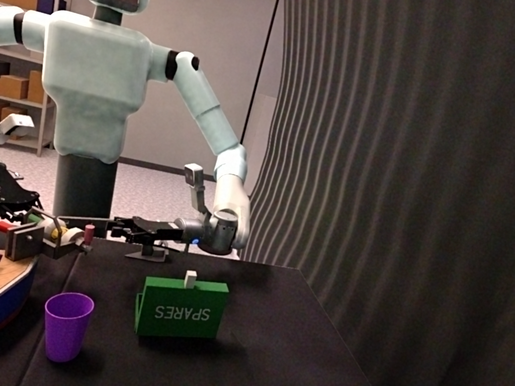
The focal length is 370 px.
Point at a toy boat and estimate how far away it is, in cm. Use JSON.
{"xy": [20, 252], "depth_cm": 60.3}
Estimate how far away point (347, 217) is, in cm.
140.3
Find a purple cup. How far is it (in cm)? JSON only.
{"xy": [62, 327], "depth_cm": 51.4}
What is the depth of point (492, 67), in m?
0.827
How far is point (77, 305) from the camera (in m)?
0.569
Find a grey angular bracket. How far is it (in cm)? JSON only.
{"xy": [159, 253], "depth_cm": 90.7}
